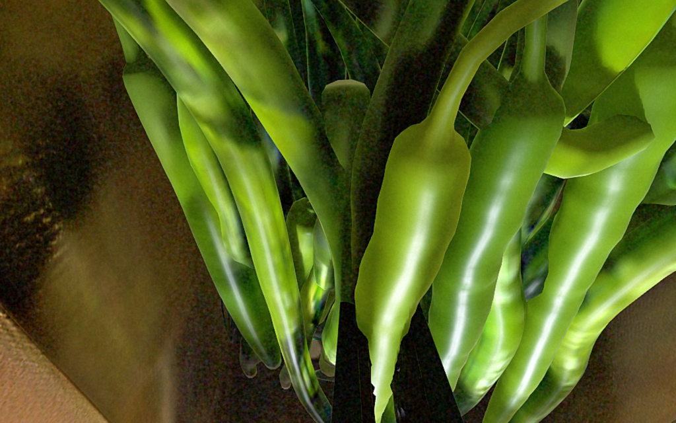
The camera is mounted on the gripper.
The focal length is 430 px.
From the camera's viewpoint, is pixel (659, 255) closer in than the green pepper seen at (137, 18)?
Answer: No.
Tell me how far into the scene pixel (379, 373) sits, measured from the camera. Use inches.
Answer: 4.2 inches.
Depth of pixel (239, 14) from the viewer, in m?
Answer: 0.070 meters.
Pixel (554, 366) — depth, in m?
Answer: 0.166 meters.
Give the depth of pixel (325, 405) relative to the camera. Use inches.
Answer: 6.8 inches.
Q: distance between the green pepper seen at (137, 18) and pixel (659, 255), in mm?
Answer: 124 millimeters.
